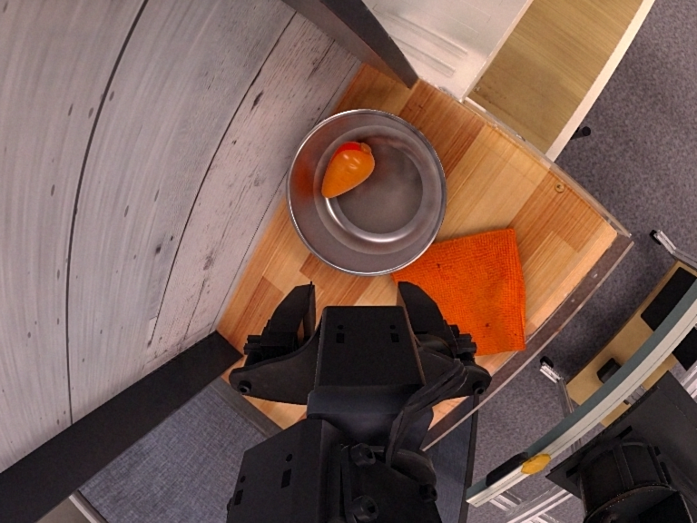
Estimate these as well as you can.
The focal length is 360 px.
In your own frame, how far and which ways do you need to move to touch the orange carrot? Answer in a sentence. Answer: Along the gripper's own axes, the orange carrot is offset from the fingertips by 0.5 centimeters to the left, 6.1 centimeters up and 10.1 centimeters forward.
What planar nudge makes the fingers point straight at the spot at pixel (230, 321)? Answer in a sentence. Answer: To aim the arm at the spot at pixel (230, 321), jog it 13.7 centimeters to the left and 12.1 centimeters down.
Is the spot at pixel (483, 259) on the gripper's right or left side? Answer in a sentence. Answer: Compared with the jaws, the spot at pixel (483, 259) is off to the right.
